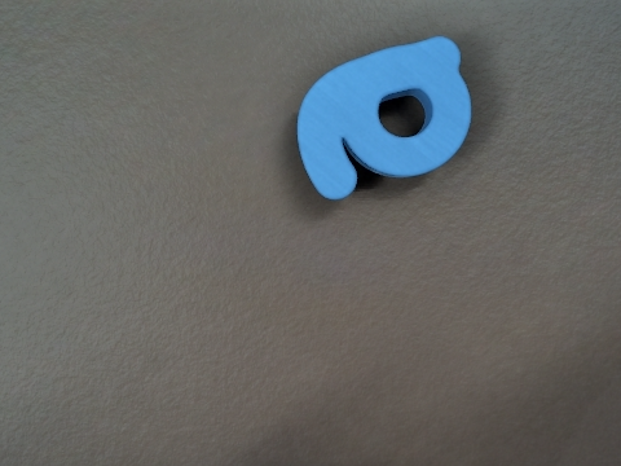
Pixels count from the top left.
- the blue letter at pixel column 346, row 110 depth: 14.9 centimetres
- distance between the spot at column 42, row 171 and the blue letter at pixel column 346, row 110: 5.9 centimetres
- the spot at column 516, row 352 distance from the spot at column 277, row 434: 4.8 centimetres
